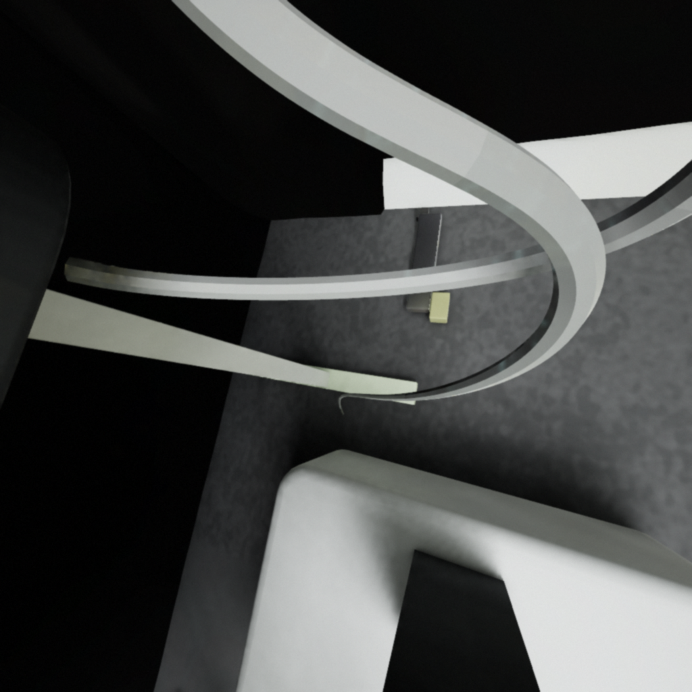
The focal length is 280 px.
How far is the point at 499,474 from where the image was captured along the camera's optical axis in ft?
2.496

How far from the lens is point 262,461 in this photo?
1002 mm

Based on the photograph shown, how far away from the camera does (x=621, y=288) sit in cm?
75.4

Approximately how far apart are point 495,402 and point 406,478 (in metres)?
0.351

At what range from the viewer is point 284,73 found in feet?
0.098

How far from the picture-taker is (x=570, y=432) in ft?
2.390

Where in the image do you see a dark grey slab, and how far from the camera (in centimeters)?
(425,251), 92.0 centimeters

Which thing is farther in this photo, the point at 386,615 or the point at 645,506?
the point at 645,506

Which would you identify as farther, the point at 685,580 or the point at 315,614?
the point at 315,614

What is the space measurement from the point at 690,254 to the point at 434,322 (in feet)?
2.118

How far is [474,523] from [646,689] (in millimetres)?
261

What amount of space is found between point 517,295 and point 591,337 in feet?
0.697

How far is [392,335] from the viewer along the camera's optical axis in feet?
3.074

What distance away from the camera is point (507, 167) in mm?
34

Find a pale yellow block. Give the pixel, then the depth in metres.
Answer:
(442,313), 0.847 metres

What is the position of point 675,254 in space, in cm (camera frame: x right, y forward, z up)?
(85.5, 73.0, 23.8)

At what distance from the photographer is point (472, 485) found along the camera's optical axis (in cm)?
70.3

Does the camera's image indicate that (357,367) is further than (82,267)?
Yes

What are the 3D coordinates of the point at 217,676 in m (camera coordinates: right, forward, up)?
(-0.410, 0.901, -1.059)
